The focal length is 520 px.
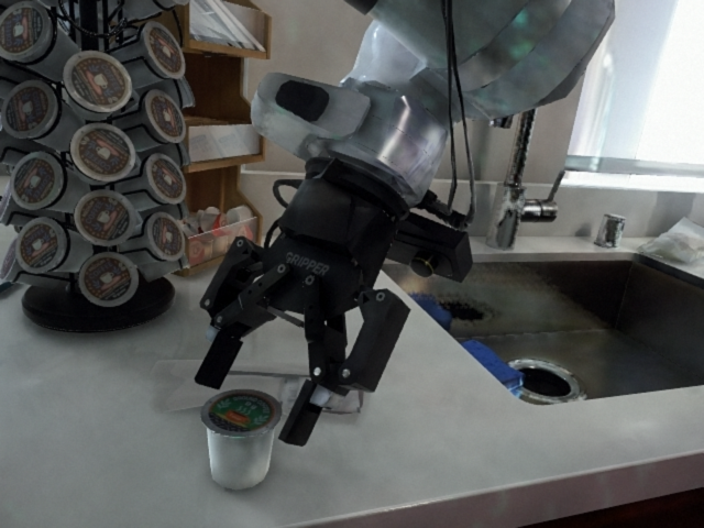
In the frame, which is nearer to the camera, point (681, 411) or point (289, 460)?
point (289, 460)

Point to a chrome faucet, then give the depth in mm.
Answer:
[502, 230], 905 mm

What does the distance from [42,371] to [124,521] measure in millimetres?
192

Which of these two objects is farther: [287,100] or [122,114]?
[122,114]

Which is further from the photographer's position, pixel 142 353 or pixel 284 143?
pixel 142 353

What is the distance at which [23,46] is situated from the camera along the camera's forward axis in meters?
0.398

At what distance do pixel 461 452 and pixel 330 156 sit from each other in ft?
0.767

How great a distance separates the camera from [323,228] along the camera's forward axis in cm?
32.1

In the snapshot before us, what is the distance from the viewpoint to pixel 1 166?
3.505 feet

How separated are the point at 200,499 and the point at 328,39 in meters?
0.699

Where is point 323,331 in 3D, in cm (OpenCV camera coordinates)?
(-1.7, 4.0, 31.0)

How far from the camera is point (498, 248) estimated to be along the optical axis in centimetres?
91.5

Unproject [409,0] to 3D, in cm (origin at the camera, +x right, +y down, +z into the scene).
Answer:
(2.8, -12.8, 25.3)

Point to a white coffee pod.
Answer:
(235, 439)

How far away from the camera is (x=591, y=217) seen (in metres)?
1.064

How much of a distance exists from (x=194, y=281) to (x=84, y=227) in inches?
8.10

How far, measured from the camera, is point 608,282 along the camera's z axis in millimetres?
1001

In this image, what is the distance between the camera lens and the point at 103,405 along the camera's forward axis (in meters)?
0.395

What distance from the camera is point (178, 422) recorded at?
384mm
